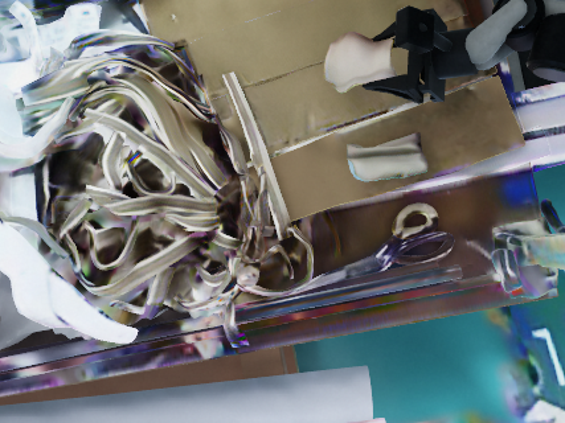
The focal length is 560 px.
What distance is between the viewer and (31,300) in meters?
0.711

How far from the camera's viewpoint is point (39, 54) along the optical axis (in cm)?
82.0

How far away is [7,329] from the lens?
0.795 metres

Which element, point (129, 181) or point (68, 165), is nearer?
point (129, 181)

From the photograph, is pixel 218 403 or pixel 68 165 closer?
pixel 68 165

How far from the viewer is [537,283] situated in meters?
0.790

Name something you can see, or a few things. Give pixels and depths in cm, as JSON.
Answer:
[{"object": "scissors", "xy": [394, 243], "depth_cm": 81.1}]

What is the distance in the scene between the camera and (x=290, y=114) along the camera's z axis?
0.835 m

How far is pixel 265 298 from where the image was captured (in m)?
0.829

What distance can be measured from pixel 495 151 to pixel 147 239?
0.505m

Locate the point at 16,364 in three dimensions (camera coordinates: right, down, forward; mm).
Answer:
(-379, 218, 808)

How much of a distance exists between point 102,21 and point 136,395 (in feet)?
3.151

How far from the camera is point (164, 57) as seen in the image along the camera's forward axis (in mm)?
875

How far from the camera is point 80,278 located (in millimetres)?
705

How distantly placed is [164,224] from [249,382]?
0.813 m

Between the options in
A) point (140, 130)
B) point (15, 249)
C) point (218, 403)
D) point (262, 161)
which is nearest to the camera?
point (15, 249)

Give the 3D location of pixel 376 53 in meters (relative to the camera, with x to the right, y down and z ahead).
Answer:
(0.122, -0.206, 0.727)

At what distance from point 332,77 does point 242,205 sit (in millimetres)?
218
